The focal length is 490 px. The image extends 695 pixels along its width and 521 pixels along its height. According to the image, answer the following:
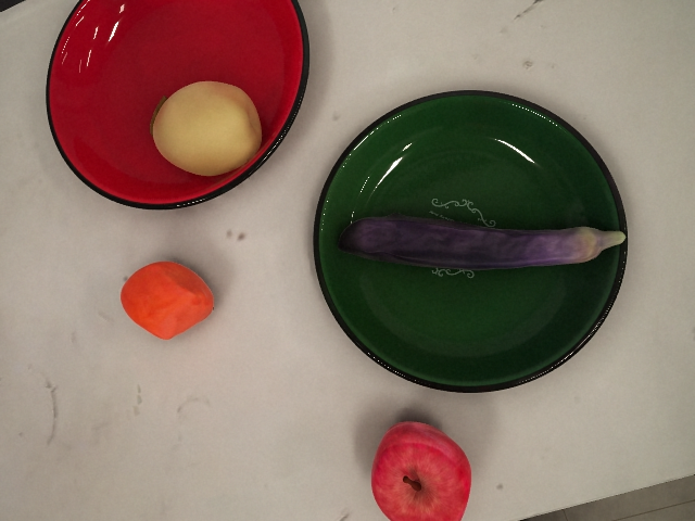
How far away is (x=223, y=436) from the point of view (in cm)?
40.6

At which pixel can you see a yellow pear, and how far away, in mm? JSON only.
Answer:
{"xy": [198, 124], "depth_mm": 372}

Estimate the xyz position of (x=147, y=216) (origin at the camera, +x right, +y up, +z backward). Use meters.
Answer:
(-0.183, 0.040, -0.445)

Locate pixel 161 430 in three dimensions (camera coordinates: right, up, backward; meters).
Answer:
(-0.160, -0.146, -0.417)

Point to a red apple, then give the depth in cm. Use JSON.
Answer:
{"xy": [400, 482], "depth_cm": 31.6}

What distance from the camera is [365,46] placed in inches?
16.66

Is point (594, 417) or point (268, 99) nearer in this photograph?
point (594, 417)

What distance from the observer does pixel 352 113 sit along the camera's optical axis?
41.8 centimetres

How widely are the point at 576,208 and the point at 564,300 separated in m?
0.069

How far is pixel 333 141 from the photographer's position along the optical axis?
41.8cm

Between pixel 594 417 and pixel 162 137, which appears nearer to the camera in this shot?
pixel 594 417

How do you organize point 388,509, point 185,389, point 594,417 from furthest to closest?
1. point 185,389
2. point 594,417
3. point 388,509

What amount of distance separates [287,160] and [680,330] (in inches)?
13.04

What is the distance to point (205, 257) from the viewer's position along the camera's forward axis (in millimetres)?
428

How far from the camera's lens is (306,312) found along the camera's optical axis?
40.5 cm

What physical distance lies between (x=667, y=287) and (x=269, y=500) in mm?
345

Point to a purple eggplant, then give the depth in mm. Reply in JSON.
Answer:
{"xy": [518, 248], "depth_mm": 348}

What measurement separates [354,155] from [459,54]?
12.7 cm

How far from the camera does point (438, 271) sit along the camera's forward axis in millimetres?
385

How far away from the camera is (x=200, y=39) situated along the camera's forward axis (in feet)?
1.487
